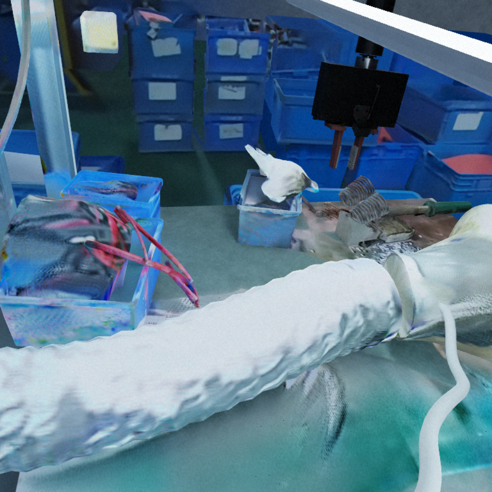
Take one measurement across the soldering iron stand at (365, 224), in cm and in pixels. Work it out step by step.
Physical size ≈ 9.3 cm
Edges: (346, 243), (387, 205)
Apparent size = √((387 - 346)² + (243 - 205)²) = 56 px
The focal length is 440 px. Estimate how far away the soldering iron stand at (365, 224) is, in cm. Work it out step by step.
Distance from the camera = focal length · physical size / apparent size = 440 · 9.3 / 56 = 73.1 cm
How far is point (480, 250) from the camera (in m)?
0.487
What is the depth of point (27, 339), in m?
0.507
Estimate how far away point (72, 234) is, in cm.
51.6
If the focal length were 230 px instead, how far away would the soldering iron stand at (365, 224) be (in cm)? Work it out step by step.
Distance from the camera = focal length · physical size / apparent size = 230 · 9.3 / 56 = 38.2 cm
